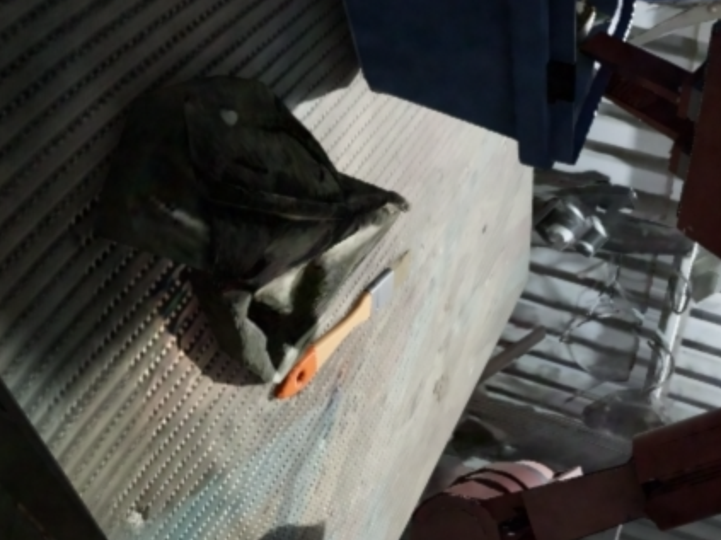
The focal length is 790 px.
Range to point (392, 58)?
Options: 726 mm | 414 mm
414 mm
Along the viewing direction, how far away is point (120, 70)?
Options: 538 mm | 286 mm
286 mm
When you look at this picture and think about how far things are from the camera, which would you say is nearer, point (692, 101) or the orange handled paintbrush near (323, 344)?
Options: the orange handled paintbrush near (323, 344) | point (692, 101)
point (692, 101)
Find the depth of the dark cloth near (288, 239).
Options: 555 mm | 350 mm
350 mm
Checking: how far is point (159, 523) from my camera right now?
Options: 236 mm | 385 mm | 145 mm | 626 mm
385 mm
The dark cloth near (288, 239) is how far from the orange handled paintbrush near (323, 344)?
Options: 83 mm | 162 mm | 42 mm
162 mm
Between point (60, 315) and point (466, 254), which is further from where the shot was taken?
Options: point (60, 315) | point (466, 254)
point (466, 254)
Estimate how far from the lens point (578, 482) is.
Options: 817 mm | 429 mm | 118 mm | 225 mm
429 mm
